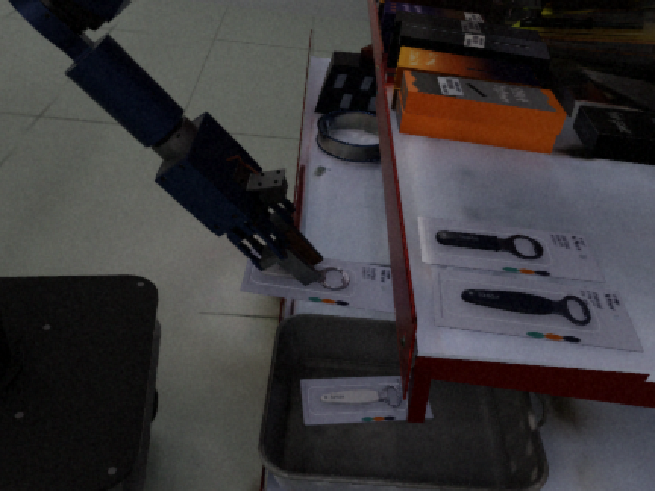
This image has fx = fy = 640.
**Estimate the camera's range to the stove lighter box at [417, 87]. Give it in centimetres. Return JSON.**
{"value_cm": 71.7}

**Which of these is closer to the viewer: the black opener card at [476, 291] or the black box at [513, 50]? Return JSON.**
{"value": "black opener card"}

